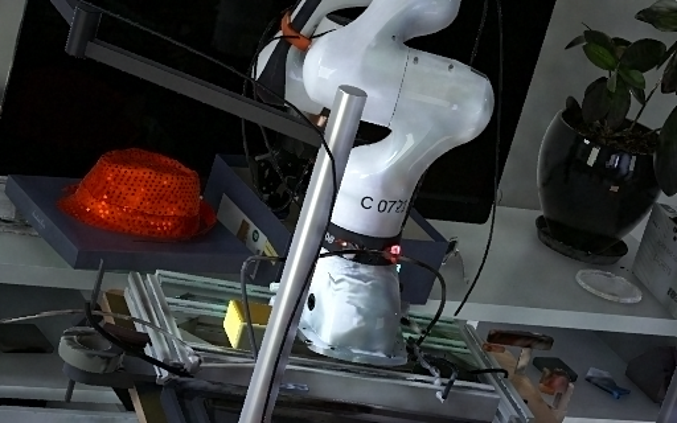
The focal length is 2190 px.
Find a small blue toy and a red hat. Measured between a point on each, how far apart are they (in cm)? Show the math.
Small blue toy: pixel (603, 384), depth ≈ 399.2 cm
Red hat: pixel (115, 193), depth ≈ 330.3 cm
Gap across the image ≈ 88.9 cm
Depth gap = 399.2 − 330.3 = 68.9 cm
Straight-line distance = √(gap across the image² + depth gap²) = √(88.9² + 68.9²) = 112.5 cm
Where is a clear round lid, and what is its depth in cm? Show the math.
Location: (623, 291)
Edge pixels: (576, 275), (641, 296)
Size in the image = √((641 − 576)² + (296 − 275)²) = 68 px
Real size ≈ 11.9 cm
Distance from the camera = focal length × real size / size in the image = 2190 × 11.9 / 68 = 383.2 cm
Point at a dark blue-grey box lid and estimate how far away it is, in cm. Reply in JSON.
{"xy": [220, 242], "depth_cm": 337.6}
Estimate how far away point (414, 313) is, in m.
3.105
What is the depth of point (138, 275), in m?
2.967
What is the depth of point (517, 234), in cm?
402.0
